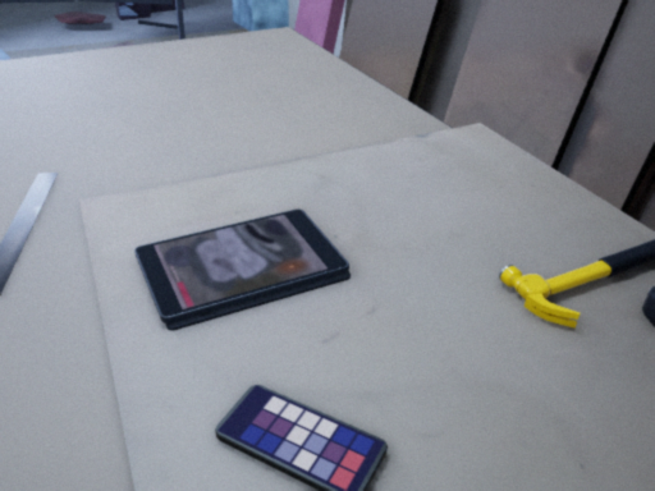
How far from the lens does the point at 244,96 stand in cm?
137.2

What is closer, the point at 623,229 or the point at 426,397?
the point at 426,397

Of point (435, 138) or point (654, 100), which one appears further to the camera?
point (654, 100)

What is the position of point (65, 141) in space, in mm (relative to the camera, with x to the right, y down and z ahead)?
(-500, -199, 1165)

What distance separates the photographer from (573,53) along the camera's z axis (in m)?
1.822

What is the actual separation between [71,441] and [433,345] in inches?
15.86

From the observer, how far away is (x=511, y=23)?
2049 millimetres

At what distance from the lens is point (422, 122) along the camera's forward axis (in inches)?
50.11

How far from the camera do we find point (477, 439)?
0.609 metres

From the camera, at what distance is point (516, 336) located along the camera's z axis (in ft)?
2.405

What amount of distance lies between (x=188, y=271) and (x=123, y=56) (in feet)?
3.292

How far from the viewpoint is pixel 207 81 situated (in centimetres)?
144.8

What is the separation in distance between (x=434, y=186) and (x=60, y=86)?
0.915 metres

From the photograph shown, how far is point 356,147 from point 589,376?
2.047 feet

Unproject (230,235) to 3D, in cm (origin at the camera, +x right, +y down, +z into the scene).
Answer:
(-13.9, -1.4, 87.4)

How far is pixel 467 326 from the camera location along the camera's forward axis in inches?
29.38

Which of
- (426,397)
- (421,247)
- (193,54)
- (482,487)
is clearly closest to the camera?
(482,487)

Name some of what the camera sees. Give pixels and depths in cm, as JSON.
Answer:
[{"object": "black phone", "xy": [294, 445], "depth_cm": 58.8}, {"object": "black tablet", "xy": [243, 253], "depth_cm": 83.9}]
